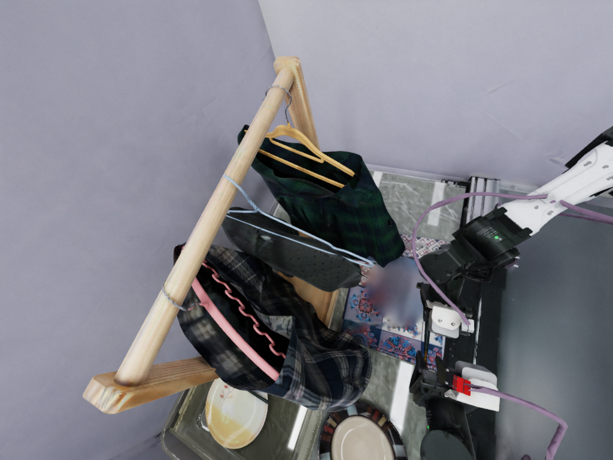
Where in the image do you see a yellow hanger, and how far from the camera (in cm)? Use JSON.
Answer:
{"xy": [299, 135], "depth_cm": 43.4}

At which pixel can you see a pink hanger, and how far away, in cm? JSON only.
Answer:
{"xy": [264, 367], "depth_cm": 28.5}

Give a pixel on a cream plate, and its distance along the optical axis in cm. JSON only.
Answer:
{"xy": [246, 414], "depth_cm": 65.2}

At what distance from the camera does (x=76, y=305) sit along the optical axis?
39.7 centimetres

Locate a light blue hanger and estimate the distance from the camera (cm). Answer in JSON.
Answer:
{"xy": [371, 265], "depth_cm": 38.3}

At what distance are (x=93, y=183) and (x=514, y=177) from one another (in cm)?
121.5

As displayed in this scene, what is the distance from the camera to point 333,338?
0.591 metres

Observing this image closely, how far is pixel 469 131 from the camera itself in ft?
2.272

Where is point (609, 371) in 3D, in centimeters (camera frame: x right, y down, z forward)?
(77.0, 36.0, 54.1)

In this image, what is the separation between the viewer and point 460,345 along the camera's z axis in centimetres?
62.2

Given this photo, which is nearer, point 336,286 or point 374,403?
point 336,286

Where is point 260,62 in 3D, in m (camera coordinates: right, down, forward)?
(-0.140, -0.506, 0.644)

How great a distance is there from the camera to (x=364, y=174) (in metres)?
0.430

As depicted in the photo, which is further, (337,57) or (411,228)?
(411,228)

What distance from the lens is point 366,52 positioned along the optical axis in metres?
0.596

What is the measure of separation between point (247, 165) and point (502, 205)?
17.32 inches

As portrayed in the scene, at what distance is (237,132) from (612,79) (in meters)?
0.907

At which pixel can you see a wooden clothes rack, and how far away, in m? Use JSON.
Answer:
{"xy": [106, 390], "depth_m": 0.204}

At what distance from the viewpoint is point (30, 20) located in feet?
0.885

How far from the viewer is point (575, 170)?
1.125ft

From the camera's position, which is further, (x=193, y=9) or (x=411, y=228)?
(x=411, y=228)

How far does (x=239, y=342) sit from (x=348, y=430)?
0.545 metres
